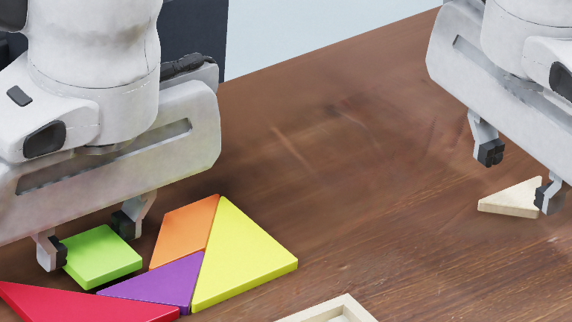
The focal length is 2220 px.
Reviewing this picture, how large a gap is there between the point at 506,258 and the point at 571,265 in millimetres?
48

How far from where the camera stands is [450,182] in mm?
1691

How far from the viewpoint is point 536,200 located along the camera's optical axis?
1.634 meters

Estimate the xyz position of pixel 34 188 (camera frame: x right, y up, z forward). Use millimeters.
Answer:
(-168, -18, 1489)

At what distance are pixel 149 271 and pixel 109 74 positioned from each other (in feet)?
0.597

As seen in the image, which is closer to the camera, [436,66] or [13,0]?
[13,0]

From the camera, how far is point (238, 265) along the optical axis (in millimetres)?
1576

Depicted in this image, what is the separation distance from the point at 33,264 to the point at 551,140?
0.379 m

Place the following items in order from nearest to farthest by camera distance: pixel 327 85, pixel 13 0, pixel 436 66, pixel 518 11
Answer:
pixel 13 0, pixel 518 11, pixel 436 66, pixel 327 85

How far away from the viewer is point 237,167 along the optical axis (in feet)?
5.541

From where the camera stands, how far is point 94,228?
1.591 m

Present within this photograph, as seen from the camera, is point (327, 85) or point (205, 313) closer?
point (205, 313)

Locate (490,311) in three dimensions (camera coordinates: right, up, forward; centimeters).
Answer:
(14.4, -10.6, 156.8)

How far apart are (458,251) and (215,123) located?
8.13 inches

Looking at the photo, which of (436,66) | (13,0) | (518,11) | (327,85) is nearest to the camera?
(13,0)

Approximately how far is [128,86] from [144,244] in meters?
0.186

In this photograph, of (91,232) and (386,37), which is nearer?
(91,232)

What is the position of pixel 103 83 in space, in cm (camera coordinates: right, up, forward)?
(-11.8, 5.1, 144.4)

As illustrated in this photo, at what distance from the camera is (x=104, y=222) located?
1.622 metres

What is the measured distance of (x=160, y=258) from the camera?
1578 mm

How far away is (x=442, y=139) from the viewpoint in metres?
1.737

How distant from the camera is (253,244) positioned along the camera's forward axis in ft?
5.243

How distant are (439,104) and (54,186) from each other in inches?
15.73
